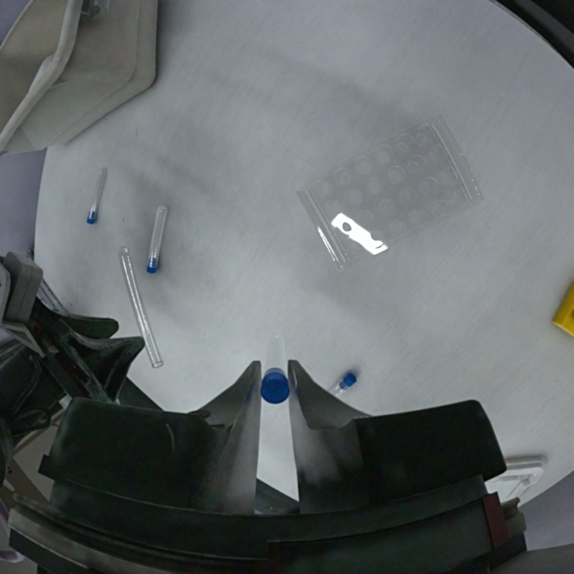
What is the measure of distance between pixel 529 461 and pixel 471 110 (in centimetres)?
44.2

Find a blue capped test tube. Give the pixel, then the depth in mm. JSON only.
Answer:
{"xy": [274, 345], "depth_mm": 166}

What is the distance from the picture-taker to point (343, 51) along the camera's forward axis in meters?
0.19

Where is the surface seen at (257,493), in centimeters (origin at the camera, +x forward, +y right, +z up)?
(43.4, -5.7, -39.6)

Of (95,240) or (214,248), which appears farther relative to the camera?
(95,240)

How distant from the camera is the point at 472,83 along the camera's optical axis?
0.16 m

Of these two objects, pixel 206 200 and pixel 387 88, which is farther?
pixel 206 200

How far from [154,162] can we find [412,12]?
1.051 ft

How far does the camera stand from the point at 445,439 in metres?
0.03

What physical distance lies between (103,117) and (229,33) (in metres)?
0.21

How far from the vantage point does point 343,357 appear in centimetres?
28.2

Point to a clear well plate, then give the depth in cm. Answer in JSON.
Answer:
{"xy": [320, 213], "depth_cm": 21.0}

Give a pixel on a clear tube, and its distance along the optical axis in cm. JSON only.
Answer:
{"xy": [131, 275], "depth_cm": 32.9}

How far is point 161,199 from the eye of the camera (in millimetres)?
294

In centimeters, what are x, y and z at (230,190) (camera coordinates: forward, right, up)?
(26.4, -5.7, 9.6)

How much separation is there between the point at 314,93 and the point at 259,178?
0.10 meters

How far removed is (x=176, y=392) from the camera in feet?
1.29

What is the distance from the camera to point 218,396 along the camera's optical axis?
0.09m

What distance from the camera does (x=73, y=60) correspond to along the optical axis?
0.14m

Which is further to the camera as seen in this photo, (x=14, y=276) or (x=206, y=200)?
(x=206, y=200)
